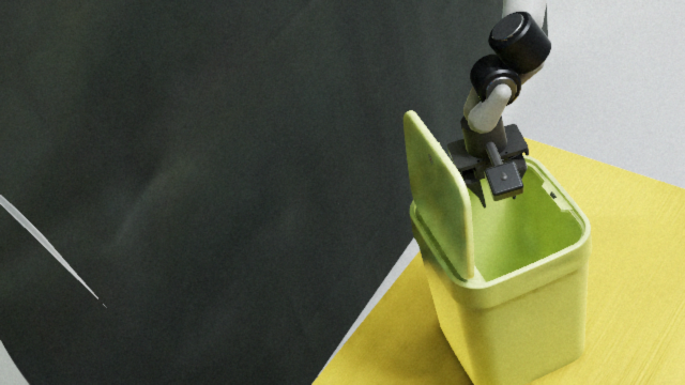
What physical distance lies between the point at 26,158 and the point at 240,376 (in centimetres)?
89.7

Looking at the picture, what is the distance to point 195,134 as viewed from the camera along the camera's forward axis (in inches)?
69.57

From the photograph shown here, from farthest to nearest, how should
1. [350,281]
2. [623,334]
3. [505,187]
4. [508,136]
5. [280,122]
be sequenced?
[350,281], [280,122], [623,334], [508,136], [505,187]

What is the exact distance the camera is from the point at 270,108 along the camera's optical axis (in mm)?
1943

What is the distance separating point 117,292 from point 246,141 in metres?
0.44

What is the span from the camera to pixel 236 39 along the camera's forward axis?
1.79 meters

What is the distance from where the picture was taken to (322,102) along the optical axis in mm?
2101

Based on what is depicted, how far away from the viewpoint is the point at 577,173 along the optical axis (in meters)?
1.76

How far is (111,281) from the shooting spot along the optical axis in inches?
63.56

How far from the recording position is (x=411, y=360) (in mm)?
1539

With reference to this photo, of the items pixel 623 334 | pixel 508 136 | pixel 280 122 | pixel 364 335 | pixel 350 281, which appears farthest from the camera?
pixel 350 281

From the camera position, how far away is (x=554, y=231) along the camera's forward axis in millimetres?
1446

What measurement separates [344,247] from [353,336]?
77.7 cm

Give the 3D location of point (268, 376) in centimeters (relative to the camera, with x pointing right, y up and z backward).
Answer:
(-17.6, -43.8, -221.6)

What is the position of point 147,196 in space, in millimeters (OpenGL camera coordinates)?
(-354, -7, -1692)

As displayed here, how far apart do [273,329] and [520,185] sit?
43.36 inches

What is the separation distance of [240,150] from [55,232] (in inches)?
20.55

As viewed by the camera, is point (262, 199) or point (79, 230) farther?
point (262, 199)

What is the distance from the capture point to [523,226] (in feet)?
4.99

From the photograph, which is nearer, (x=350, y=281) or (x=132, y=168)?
(x=132, y=168)

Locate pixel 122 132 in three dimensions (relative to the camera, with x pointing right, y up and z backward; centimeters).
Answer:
(-37.4, 10.3, -158.9)

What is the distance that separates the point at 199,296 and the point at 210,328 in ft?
0.31

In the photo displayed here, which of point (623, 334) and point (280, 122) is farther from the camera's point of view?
point (280, 122)
